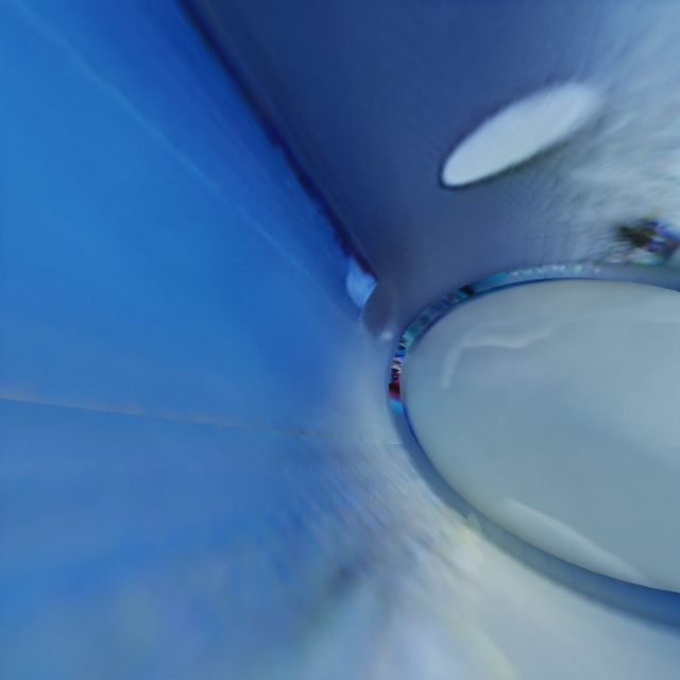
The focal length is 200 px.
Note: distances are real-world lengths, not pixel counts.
direct distance the point at <109, 364>–the point at <223, 525>	2.8 centimetres
the point at <621, 223> depth estimate	8.7 centimetres
the point at <372, 158> camera depth	7.5 centimetres
3D distance between the point at <372, 158> and the point at <533, 224>	9.0 centimetres
the point at <601, 4> depth	5.0 centimetres
closest to lens, the point at <239, 102> or the point at <533, 224>	the point at <239, 102>
